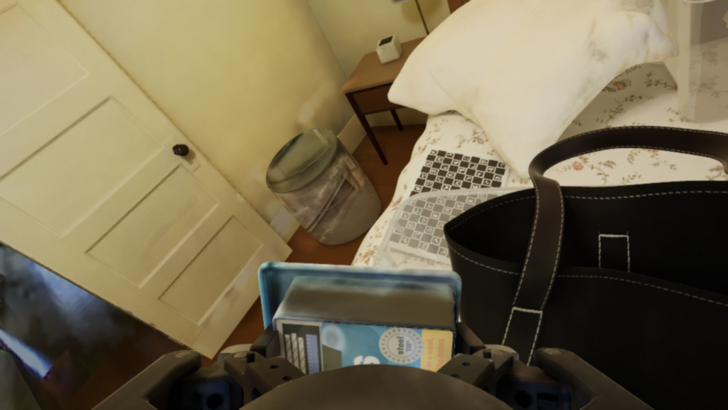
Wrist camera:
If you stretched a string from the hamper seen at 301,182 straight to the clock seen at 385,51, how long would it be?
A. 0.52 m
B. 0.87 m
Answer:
B
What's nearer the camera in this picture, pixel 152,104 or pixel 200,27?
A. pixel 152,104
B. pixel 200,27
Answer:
A
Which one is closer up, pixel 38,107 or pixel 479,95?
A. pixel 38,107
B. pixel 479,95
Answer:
B
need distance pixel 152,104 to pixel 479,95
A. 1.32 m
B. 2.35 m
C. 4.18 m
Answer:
A
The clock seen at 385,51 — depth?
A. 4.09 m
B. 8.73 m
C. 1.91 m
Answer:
C
